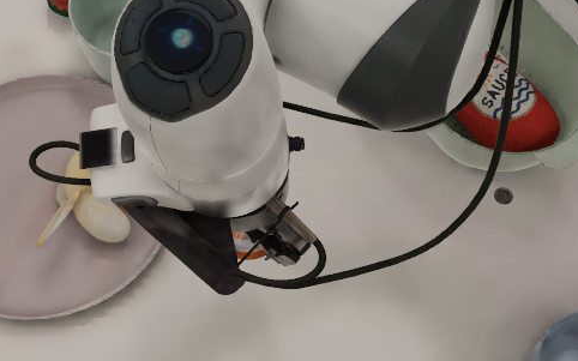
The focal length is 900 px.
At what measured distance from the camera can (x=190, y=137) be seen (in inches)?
17.81

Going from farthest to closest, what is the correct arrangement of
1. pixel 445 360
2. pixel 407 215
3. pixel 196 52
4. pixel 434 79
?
pixel 407 215, pixel 445 360, pixel 434 79, pixel 196 52

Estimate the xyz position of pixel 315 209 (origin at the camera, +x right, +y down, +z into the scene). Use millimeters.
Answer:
(28, 30, 929)

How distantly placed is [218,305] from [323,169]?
18.2 cm

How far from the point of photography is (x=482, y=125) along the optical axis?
915mm

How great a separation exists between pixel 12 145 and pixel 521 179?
0.533 m

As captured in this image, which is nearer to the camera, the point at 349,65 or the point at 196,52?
the point at 196,52

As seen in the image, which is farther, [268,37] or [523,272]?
[523,272]

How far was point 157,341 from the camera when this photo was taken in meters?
0.865

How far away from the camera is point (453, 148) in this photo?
89.2cm

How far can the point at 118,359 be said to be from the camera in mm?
857

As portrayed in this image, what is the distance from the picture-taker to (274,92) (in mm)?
480

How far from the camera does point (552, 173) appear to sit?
954 millimetres

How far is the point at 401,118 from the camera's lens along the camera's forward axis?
499 millimetres

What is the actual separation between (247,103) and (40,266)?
0.507 meters

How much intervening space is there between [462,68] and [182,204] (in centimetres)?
19.8

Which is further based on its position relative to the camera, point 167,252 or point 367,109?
point 167,252

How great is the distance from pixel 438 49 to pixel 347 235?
0.464 metres

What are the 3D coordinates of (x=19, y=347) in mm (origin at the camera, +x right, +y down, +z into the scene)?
(-255, 158, 860)

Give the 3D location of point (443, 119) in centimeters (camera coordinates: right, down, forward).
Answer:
(10.3, -4.1, 59.9)

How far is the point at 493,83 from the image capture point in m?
0.907

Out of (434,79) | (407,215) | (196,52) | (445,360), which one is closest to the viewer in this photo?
(196,52)

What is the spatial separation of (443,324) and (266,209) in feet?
1.080
